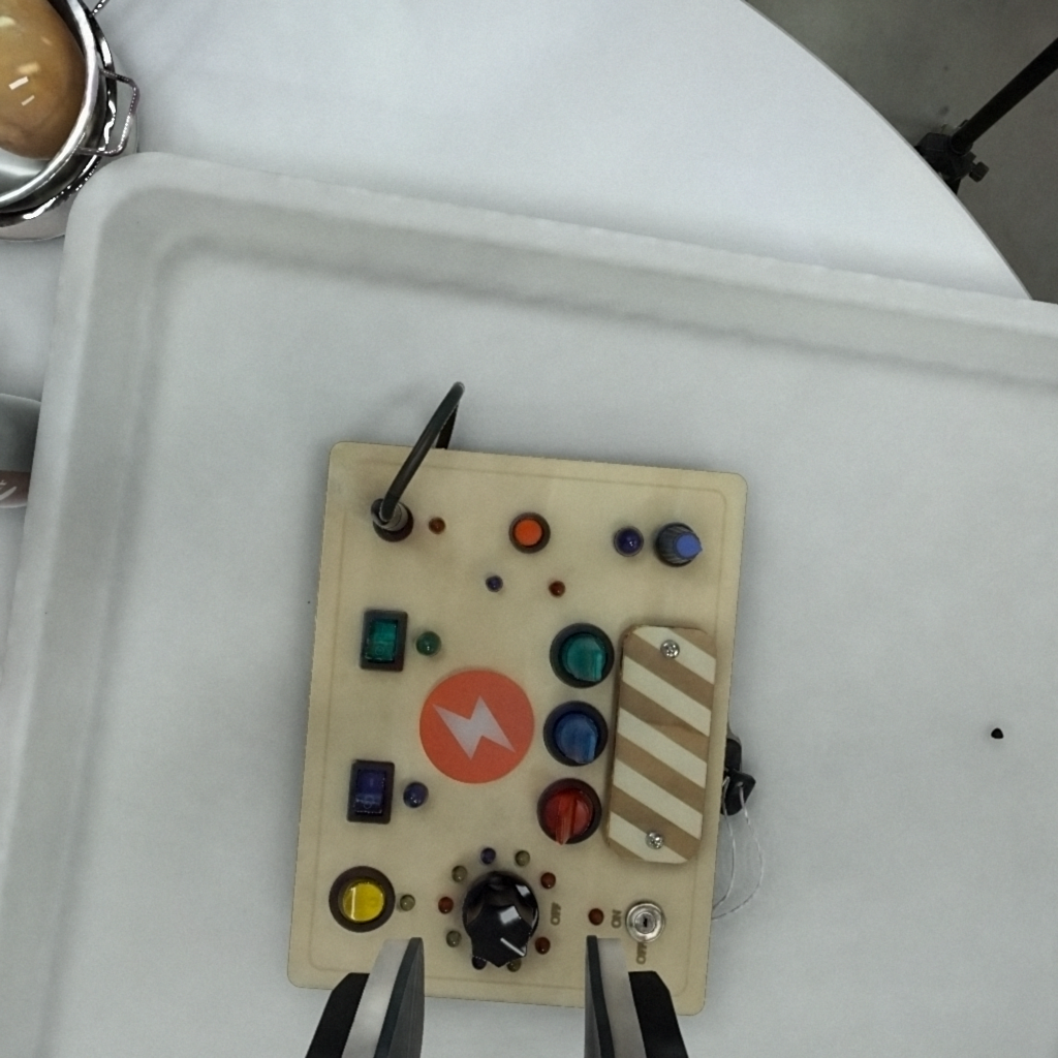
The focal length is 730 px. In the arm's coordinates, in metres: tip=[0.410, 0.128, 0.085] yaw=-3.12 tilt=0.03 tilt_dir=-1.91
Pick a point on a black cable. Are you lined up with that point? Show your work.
Black cable: at (417, 454)
Where the gripper would land: (510, 765)
Gap right in the image ≈ -0.027 m
Gap up in the image ≈ 0.107 m
Image right, in the arm's axes = (cos(yaw), sin(yaw)) = (cos(-3.12), sin(-3.12)) = (-1.000, -0.022)
Image up, in the arm's axes = (-sin(yaw), cos(yaw)) = (0.022, -1.000)
Move = gap right × image right + gap up × image up = -0.027 × (-1.000, -0.022) + 0.107 × (0.022, -1.000) = (0.029, -0.106) m
Target = tip + move = (0.410, 0.128) + (0.029, -0.106) = (0.439, 0.022) m
Distance to move = √(0.029² + (-0.106)²) = 0.110 m
Lined up (within 0.02 m)? 0.110 ≥ 0.02, so no
